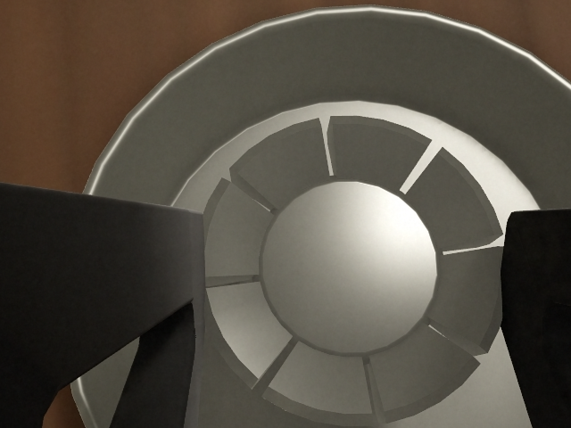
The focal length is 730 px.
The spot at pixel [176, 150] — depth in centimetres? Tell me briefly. Looks like 13.4 centimetres.
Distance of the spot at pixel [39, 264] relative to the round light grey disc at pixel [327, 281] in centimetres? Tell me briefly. Best guess: 6.7 centimetres.
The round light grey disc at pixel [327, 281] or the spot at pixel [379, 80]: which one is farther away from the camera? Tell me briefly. It's the spot at pixel [379, 80].
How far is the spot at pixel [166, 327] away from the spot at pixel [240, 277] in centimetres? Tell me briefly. Approximately 1.9 centimetres.
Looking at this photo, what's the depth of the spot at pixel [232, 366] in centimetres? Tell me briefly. Roughly 9.1 centimetres.
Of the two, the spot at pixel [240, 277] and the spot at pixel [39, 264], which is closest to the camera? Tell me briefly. The spot at pixel [39, 264].
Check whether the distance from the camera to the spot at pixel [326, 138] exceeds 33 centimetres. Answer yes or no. No
